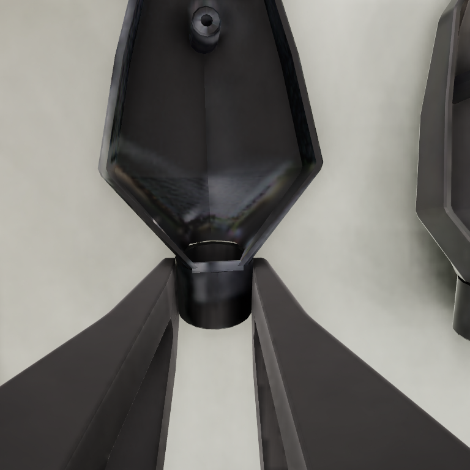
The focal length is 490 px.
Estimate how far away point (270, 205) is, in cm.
11.4
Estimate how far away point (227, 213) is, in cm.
11.9
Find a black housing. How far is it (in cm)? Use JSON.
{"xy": [227, 138], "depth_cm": 11.9}
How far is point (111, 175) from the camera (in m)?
0.101
